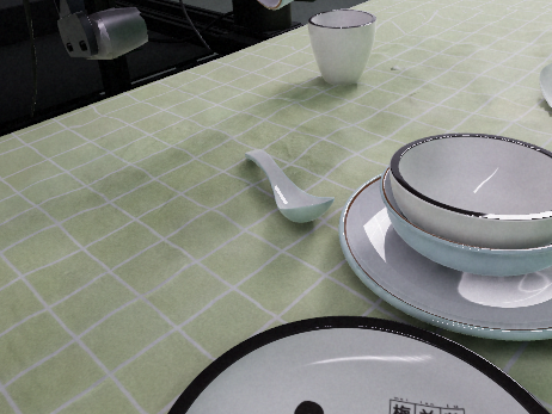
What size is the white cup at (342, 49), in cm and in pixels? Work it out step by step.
Real span ~ 9.5 cm
Edges: (342, 9), (342, 85)
Span in the image = 85 - 9 = 76 px
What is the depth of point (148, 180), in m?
0.50
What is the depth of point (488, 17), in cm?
84.2
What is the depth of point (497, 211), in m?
0.38
